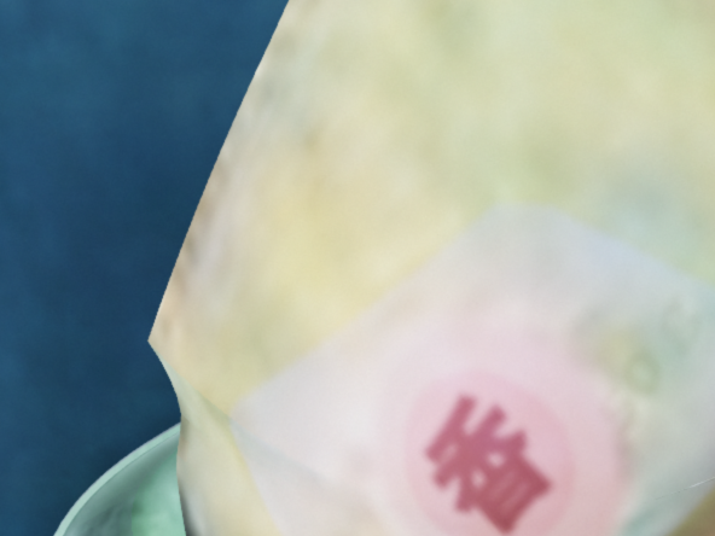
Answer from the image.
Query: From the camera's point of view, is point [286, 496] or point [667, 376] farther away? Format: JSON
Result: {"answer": "point [286, 496]"}
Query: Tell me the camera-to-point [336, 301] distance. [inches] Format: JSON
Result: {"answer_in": 4.6}
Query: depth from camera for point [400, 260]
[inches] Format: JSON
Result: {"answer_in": 4.4}
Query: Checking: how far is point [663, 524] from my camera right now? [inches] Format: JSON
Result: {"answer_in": 4.0}
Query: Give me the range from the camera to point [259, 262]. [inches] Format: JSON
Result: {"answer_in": 5.0}
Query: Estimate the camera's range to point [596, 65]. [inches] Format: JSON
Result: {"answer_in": 4.3}
